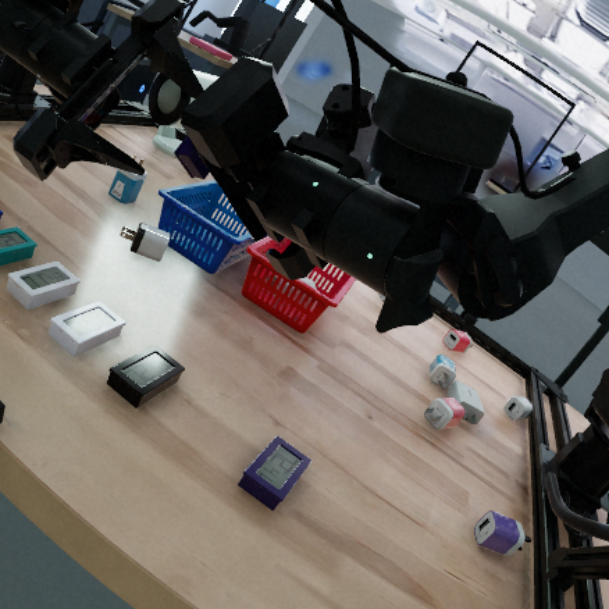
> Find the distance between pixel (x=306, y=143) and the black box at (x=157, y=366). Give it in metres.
I'd say 0.194 m.
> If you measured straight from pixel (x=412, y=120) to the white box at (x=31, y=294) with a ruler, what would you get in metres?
0.304 m
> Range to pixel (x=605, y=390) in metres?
Roughly 0.487 m from the viewpoint.
